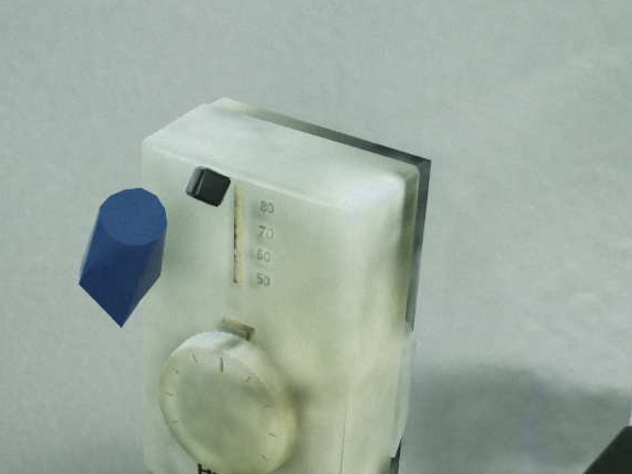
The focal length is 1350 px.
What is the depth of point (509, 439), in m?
0.402
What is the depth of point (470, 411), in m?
0.404
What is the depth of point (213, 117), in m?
0.382
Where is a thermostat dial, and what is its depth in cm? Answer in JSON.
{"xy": [233, 377], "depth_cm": 37.3}
